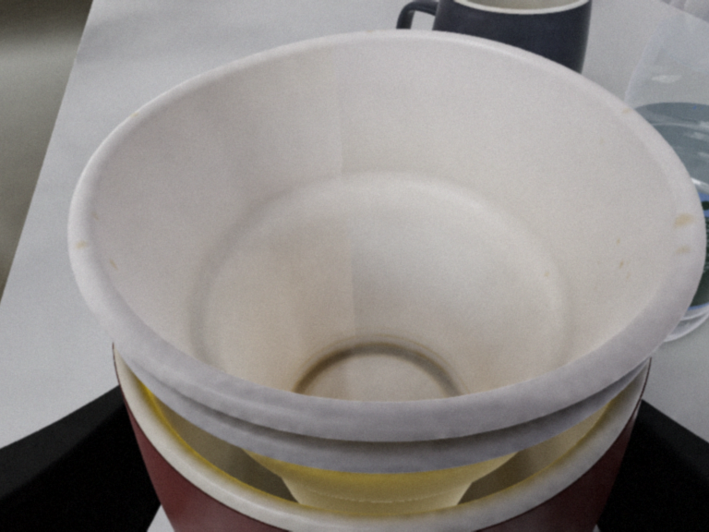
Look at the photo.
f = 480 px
How far away from the viewer does the yellow cup at (359, 321) sit? A rough figure will do. Write numbers in words.
Thirteen centimetres.
distance camera point (592, 222)
A rough figure will do. Write numbers in words.
Seven centimetres.
Pick the farther one: point (521, 417) or point (233, 320).
Point (233, 320).
I want to know how far point (696, 395) is from the camera. A rough figure will do. Write numbers in words.
Eighteen centimetres.
As seen in the photo, which lies farther from the camera: point (79, 330) or point (528, 292)?
Point (79, 330).
Please tell me the depth of point (563, 99) as seen from the camera. A rough figure will do. Write numbers in words.
Seven centimetres.
Could you tell me how far apart point (592, 222) and the yellow cup at (359, 321) really are? A rough figure will do. Write numbers in words.
Seven centimetres.
